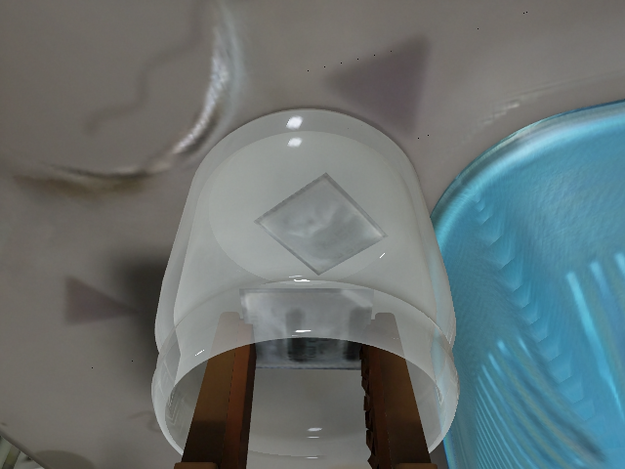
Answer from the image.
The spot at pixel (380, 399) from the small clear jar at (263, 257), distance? Roughly 0.036 meters.
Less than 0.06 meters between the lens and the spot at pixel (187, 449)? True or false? False.
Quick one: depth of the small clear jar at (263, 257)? Roughly 0.098 meters.
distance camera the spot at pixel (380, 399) Roughly 0.103 meters.
